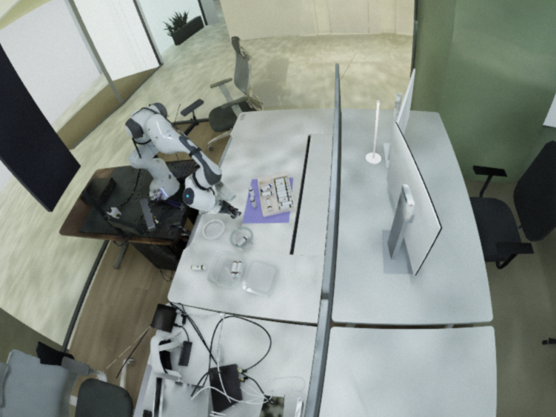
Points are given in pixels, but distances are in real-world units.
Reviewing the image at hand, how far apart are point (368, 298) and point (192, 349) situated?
834 mm

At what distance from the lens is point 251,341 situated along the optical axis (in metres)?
1.17

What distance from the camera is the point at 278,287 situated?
131.0cm

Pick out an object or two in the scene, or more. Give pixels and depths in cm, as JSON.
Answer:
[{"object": "wooden tray", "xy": [266, 181], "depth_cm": 171.0}, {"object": "chair", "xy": [224, 113], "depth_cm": 287.8}, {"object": "small clear bowl", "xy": [240, 232], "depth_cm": 149.0}]

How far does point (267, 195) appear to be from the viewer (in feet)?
5.40

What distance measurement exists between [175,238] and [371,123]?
1514 mm

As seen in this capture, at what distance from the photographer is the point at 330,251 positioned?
3.044 feet

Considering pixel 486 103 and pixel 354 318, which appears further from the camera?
pixel 486 103

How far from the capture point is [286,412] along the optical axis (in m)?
0.95

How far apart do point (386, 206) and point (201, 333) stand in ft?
3.73

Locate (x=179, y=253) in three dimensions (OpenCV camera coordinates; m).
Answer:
(-0.751, 0.344, 2.094)

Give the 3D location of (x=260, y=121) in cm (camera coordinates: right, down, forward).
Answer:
(-13.6, -66.4, 214.2)

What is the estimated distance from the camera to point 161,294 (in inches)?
85.63

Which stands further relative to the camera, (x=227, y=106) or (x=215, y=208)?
(x=227, y=106)

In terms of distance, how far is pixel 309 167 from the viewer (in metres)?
1.75

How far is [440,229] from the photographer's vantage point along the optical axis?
2.680 feet

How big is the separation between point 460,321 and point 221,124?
2570 millimetres

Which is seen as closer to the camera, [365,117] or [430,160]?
[430,160]
